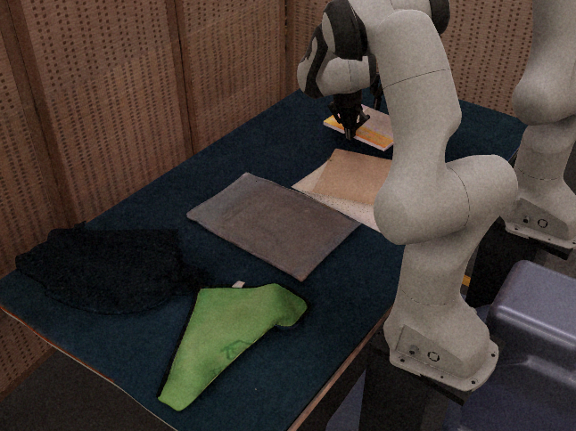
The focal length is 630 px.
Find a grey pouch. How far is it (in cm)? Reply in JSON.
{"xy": [301, 246], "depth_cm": 139.5}
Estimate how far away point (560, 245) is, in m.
1.44
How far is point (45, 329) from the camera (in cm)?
119.5
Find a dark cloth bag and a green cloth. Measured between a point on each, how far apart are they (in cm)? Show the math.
Dark cloth bag: pixel (103, 259), depth ≈ 131.9 cm
Green cloth: pixel (231, 321), depth ≈ 122.4 cm
Difference in the image plane ≈ 30.7 cm
Depth difference = 131.9 - 122.4 = 9.5 cm
Straight-line distance = √(difference in the image plane² + depth difference²) = √(30.7² + 9.5²) = 32.1 cm
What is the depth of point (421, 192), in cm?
93.5
